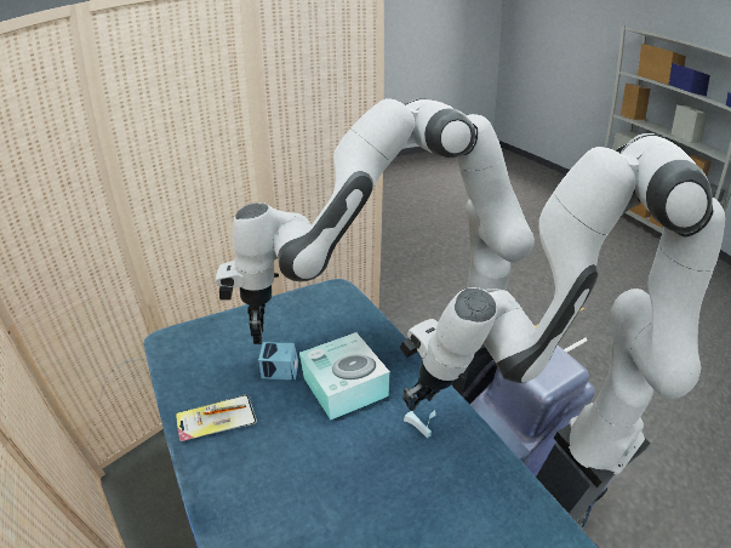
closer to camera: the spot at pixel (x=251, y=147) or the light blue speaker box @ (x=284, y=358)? The light blue speaker box @ (x=284, y=358).
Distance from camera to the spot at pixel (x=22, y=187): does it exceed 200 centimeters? No.
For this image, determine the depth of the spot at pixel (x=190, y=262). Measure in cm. Around 154.2 centimeters.
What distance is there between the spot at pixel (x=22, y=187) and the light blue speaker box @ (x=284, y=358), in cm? Around 90.2 centimeters.
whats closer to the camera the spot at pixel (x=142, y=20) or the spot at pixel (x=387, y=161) The spot at pixel (x=387, y=161).
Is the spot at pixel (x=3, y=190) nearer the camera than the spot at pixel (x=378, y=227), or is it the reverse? The spot at pixel (x=3, y=190).
